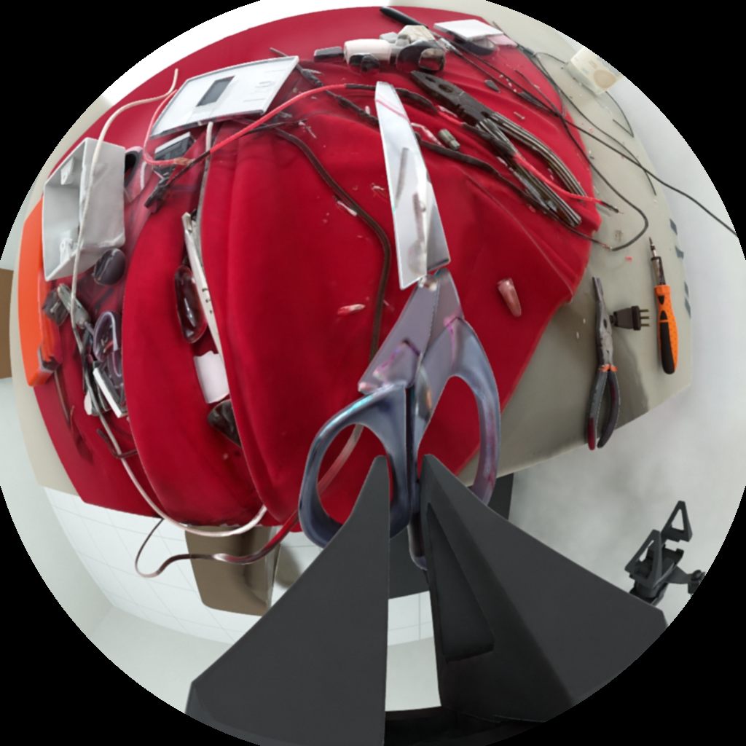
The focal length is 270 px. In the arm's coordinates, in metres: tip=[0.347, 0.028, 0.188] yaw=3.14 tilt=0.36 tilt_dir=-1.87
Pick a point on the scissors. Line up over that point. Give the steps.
Scissors: at (428, 347)
Where the gripper would land: (372, 406)
Error right in the picture: about 0.007 m
Error up in the picture: about 0.038 m
Picture right, in the arm's axes = (cos(yaw), sin(yaw)) = (cos(3.14), sin(3.14)) = (-1.000, 0.002)
Picture up, in the arm's axes = (-sin(yaw), cos(yaw)) = (-0.002, -1.000)
Move = error right * picture right + error up * picture up = 0.007 * (-1.000, 0.002) + 0.038 * (-0.002, -1.000) = (-0.007, -0.038) m
Target = tip + move = (0.347, 0.028) + (-0.007, -0.038) = (0.340, -0.010) m
Distance to move = sqrt((-0.007)^2 + (-0.038)^2) = 0.039 m
Lined up before the move (within 0.02 m)? 0.039 >= 0.02, so no
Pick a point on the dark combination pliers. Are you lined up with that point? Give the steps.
Dark combination pliers: at (492, 120)
Where the gripper would land: (372, 406)
Error right in the picture: about 0.112 m
Error up in the picture: about 0.256 m
Picture right, in the arm's axes = (cos(yaw), sin(yaw)) = (cos(3.14), sin(3.14)) = (-1.000, 0.002)
Picture up, in the arm's axes = (-sin(yaw), cos(yaw)) = (-0.002, -1.000)
Move = error right * picture right + error up * picture up = 0.112 * (-1.000, 0.002) + 0.256 * (-0.002, -1.000) = (-0.113, -0.256) m
Target = tip + move = (0.347, 0.028) + (-0.113, -0.256) = (0.234, -0.228) m
Distance to move = sqrt((-0.113)^2 + (-0.256)^2) = 0.280 m
Lined up (within 0.02 m)? 0.280 >= 0.02, so no
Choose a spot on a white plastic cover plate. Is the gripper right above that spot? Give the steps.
White plastic cover plate: at (245, 98)
Where the gripper would land: (372, 406)
Error right in the picture: about -0.103 m
Error up in the picture: about 0.243 m
Picture right, in the arm's axes = (cos(yaw), sin(yaw)) = (cos(3.14), sin(3.14)) = (-1.000, 0.002)
Picture up, in the arm's axes = (-sin(yaw), cos(yaw)) = (-0.002, -1.000)
Move = error right * picture right + error up * picture up = -0.103 * (-1.000, 0.002) + 0.243 * (-0.002, -1.000) = (0.103, -0.243) m
Target = tip + move = (0.347, 0.028) + (0.103, -0.243) = (0.450, -0.215) m
Distance to move = sqrt(0.103^2 + (-0.243)^2) = 0.264 m
Lined up (within 0.02 m)? 0.264 >= 0.02, so no
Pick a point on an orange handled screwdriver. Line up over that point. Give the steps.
Orange handled screwdriver: at (667, 331)
Where the gripper would land: (372, 406)
Error right in the picture: about 0.373 m
Error up in the picture: about 0.073 m
Picture right, in the arm's axes = (cos(yaw), sin(yaw)) = (cos(3.14), sin(3.14)) = (-1.000, 0.002)
Picture up, in the arm's axes = (-sin(yaw), cos(yaw)) = (-0.002, -1.000)
Move = error right * picture right + error up * picture up = 0.373 * (-1.000, 0.002) + 0.073 * (-0.002, -1.000) = (-0.373, -0.072) m
Target = tip + move = (0.347, 0.028) + (-0.373, -0.072) = (-0.026, -0.044) m
Distance to move = sqrt((-0.373)^2 + (-0.072)^2) = 0.380 m
Lined up before the move (within 0.02 m)? 0.380 >= 0.02, so no
